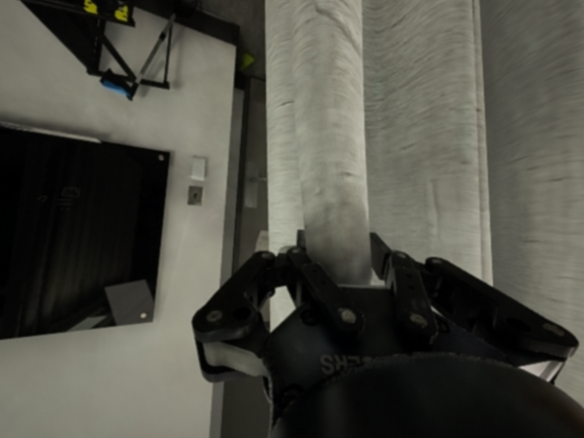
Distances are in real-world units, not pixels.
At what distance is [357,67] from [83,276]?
1.338m

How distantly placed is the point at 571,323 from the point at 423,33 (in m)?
0.393

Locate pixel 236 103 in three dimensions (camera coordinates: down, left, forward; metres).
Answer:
(-0.996, 0.468, 1.669)

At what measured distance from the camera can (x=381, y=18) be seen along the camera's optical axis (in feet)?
0.785

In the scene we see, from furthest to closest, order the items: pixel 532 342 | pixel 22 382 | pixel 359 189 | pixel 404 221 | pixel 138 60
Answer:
pixel 138 60 > pixel 22 382 > pixel 404 221 > pixel 359 189 > pixel 532 342

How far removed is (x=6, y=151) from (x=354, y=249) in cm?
151.2

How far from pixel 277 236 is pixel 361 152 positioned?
0.404 feet

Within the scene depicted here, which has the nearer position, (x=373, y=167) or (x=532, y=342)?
(x=532, y=342)

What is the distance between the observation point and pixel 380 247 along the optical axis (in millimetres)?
136

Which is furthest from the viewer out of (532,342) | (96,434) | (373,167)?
(96,434)

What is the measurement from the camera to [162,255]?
106.9 cm

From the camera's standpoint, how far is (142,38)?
1.114m

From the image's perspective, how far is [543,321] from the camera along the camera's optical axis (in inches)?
2.80

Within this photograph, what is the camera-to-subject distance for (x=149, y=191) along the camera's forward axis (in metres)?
1.048

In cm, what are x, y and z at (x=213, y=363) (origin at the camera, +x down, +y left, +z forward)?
(5.5, 2.9, 7.5)

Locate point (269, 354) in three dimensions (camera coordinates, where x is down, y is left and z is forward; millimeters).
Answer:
(44, 7, 64)

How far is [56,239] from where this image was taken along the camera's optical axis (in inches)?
35.86

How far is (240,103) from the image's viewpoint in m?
1.684

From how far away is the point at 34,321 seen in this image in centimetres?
86.9

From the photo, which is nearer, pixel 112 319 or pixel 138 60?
pixel 112 319

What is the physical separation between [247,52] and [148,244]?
1561mm

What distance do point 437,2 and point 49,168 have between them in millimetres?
1452

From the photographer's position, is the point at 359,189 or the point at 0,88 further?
the point at 0,88
